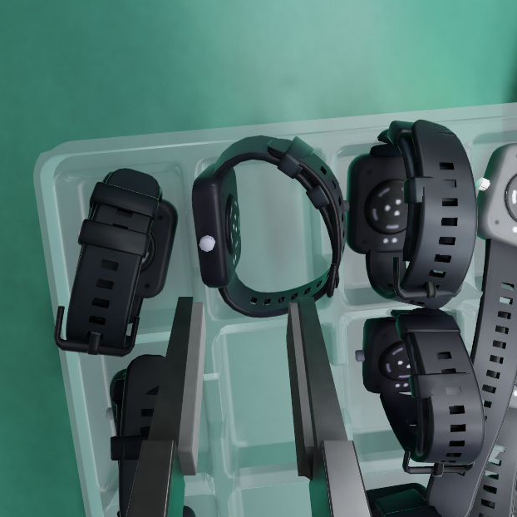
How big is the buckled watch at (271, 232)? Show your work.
True size: about 7.1 cm
Edges: (259, 135), (282, 314)
Size in the image = sqrt((282 - 259)^2 + (314 - 135)^2) = 180 px
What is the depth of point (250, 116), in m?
0.200
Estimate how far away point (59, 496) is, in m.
0.222
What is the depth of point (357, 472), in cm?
8.7
